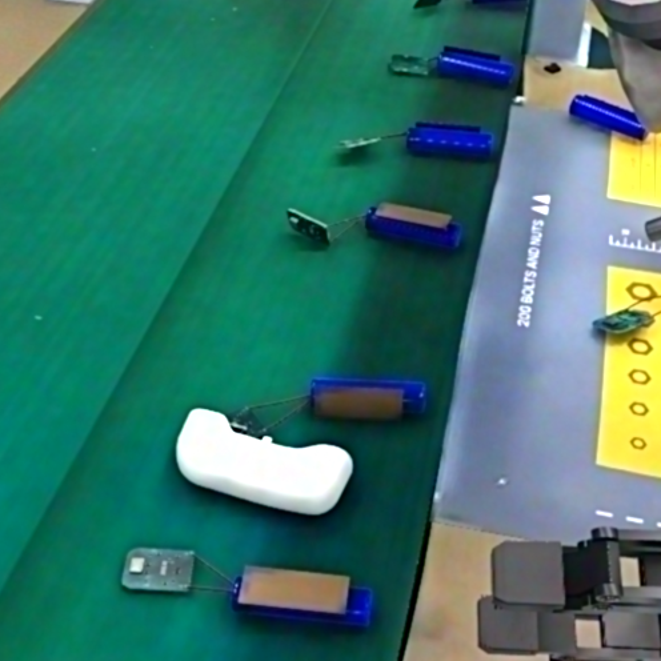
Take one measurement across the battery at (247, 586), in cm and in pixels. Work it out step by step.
Real size: about 12.7 cm
Endpoints: (124, 566), (370, 607)
Apparent size = sqrt((370 - 124)^2 + (607 - 566)^2) = 249 px
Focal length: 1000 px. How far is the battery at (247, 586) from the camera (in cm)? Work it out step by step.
Depth = focal length * real size / apparent size = 1000 * 12.7 / 249 = 51.0 cm
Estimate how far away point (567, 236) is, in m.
0.713
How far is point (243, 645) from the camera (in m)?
0.483
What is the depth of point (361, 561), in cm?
51.9
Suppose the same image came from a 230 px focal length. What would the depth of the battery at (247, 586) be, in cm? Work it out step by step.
Depth = focal length * real size / apparent size = 230 * 12.7 / 249 = 11.7 cm
